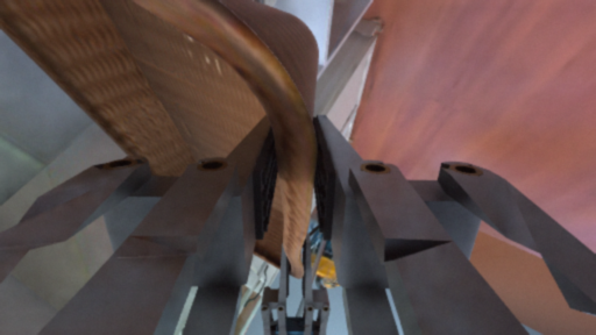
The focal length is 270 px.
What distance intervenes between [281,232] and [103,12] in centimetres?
28.4

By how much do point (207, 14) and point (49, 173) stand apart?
0.55 meters

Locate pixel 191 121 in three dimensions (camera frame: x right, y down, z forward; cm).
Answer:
(-10.9, -4.7, 27.7)

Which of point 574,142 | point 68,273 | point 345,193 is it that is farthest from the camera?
point 574,142

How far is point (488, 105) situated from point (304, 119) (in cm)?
134.0

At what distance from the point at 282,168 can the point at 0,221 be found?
545 mm

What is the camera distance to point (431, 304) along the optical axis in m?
0.02

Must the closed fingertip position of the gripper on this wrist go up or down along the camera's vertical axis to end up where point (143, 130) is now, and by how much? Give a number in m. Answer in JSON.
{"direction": "up", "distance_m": 0.026}

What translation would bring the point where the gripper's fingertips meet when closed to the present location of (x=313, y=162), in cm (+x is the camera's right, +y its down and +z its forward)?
(0.6, 1.3, -4.9)

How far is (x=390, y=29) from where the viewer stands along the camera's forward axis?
3.531 feet

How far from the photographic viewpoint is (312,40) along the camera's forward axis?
119mm

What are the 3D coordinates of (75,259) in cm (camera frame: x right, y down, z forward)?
(-31.4, 13.0, 38.2)

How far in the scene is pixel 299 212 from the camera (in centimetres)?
12.4

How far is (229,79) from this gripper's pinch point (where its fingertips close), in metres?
0.08

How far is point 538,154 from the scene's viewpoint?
1192 millimetres

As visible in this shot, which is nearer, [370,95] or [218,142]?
[218,142]

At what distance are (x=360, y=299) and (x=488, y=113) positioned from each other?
138.1cm

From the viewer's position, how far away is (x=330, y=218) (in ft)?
0.23

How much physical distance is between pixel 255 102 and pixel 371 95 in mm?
1304

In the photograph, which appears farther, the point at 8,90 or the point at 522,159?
the point at 522,159

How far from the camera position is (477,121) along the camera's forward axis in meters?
1.21

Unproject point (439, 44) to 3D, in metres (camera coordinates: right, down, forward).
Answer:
(0.539, -0.468, 1.033)

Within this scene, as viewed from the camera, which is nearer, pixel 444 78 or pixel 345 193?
pixel 345 193

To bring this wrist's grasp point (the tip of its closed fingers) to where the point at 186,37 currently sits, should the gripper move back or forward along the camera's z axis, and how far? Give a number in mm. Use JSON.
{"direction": "forward", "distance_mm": 35}

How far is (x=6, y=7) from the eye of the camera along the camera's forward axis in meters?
0.17

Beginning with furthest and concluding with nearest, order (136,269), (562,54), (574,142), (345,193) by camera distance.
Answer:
1. (574,142)
2. (562,54)
3. (345,193)
4. (136,269)

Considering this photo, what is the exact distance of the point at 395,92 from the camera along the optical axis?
1299 millimetres
